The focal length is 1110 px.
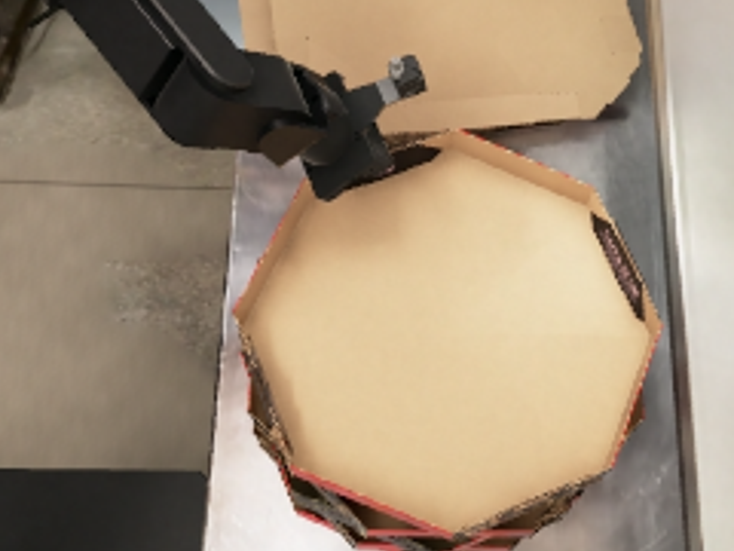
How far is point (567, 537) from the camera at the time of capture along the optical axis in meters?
1.12

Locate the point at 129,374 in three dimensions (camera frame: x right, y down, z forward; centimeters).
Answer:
(-42.8, 18.4, 213.8)

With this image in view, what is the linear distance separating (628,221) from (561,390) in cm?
34.1

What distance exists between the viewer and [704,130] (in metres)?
1.12

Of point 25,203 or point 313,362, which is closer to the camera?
point 313,362

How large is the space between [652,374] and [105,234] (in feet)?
4.45

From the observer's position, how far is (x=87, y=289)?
2.21 metres

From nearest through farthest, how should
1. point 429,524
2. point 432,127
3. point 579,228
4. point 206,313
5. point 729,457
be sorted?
1. point 429,524
2. point 729,457
3. point 579,228
4. point 432,127
5. point 206,313

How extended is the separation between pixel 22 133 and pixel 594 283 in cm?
161.5

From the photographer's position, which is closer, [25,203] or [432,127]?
[432,127]

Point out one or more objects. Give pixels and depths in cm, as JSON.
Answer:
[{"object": "pizza box", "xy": [441, 267], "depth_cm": 103.9}]

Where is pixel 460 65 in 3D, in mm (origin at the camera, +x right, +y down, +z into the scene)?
(111, -245, 1297)

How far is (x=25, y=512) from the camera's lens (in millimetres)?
1789

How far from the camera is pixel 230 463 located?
1.16 m

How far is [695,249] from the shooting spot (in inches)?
41.94

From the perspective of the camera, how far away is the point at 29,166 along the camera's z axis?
2318 millimetres

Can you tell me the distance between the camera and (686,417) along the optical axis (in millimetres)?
1013

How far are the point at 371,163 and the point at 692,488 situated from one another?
413mm
